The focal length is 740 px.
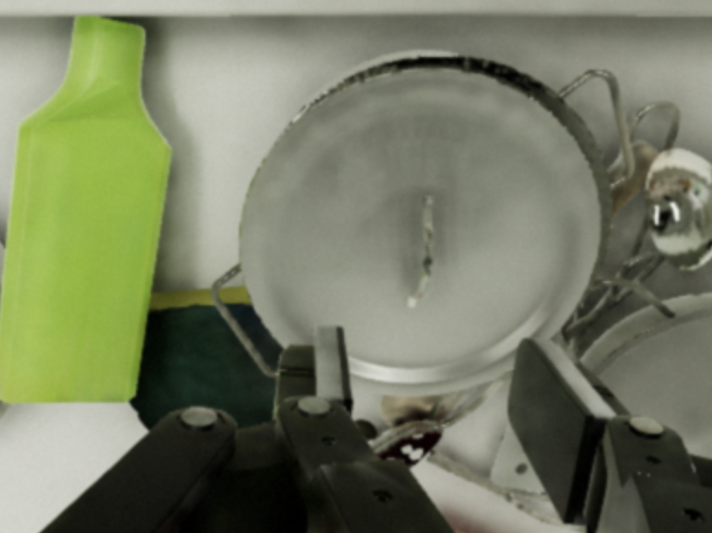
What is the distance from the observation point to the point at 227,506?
0.112 metres

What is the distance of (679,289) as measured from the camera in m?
0.264

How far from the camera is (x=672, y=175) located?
0.223m

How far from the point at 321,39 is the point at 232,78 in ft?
0.095

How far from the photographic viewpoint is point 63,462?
0.286 meters

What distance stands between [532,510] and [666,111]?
0.167m

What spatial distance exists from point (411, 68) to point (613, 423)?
0.330ft

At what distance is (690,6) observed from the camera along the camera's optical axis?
7.54 inches

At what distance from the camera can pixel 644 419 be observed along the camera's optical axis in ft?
0.412

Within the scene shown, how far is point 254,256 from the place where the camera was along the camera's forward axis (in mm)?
205

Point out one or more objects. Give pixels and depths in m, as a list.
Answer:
- steel pot (401,61): 0.185 m
- shiny silver utensil (676,225): 0.221 m

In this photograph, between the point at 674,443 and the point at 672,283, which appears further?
the point at 672,283

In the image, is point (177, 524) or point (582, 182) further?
point (582, 182)

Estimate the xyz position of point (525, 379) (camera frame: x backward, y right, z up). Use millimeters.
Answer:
(-162, 36, -24)

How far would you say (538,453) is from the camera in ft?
0.497

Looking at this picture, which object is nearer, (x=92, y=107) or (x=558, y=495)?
(x=558, y=495)

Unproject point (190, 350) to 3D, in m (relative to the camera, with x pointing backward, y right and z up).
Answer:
(-0.246, -0.056, -0.028)

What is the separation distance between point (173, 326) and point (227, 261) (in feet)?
0.092
